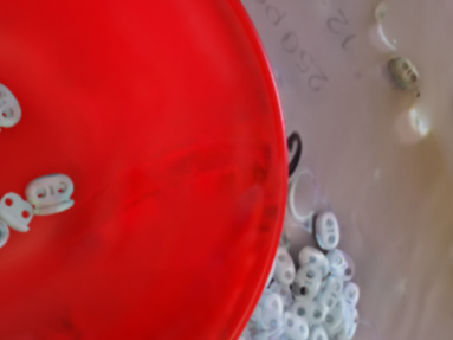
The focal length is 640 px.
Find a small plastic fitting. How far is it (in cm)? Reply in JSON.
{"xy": [4, 211], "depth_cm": 30.0}
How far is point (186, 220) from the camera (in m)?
0.32
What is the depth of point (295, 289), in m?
0.37
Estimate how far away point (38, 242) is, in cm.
31.2
